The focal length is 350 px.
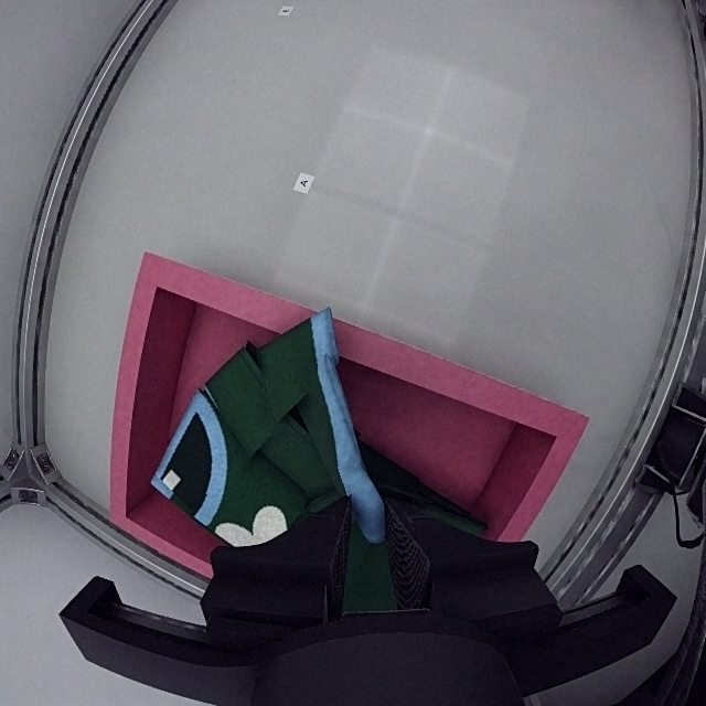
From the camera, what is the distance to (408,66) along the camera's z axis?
25.8cm

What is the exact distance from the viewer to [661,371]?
0.27 m

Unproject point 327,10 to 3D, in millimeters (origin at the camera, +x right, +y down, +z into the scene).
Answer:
(-28, -375, 251)

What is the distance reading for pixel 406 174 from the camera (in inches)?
10.90

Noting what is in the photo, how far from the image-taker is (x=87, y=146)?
0.28 metres

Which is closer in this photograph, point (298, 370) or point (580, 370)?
point (298, 370)

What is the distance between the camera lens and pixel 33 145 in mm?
228

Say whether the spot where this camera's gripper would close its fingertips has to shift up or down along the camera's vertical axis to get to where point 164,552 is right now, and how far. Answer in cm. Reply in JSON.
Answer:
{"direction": "down", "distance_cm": 12.8}

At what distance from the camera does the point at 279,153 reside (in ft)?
0.93

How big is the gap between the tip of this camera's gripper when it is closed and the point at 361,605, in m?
0.19

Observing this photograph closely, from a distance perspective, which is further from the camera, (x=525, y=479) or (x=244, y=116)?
(x=244, y=116)

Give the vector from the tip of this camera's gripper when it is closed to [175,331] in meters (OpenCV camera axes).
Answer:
(-0.164, -0.089, 0.134)

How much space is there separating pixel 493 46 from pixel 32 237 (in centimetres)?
56.1

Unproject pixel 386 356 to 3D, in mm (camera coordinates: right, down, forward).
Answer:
(22, 2, 225)

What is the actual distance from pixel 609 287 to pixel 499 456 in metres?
0.20

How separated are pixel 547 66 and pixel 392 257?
0.28 meters

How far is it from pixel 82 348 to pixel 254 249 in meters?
0.25

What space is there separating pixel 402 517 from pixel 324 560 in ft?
0.15

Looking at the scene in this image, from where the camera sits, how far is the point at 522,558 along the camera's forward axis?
7.4 cm

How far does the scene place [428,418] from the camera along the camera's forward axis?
0.993 feet

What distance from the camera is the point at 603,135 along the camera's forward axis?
0.811 feet

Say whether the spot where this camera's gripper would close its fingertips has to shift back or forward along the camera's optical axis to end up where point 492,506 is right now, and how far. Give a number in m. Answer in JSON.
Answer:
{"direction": "forward", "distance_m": 0.123}

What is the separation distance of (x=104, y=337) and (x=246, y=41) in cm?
36.9

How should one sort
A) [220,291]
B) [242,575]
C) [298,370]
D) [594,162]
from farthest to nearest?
[594,162] → [220,291] → [298,370] → [242,575]

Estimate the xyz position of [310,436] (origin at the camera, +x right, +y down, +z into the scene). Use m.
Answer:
(-0.027, 0.052, 0.214)

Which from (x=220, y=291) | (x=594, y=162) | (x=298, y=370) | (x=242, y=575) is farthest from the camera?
(x=594, y=162)
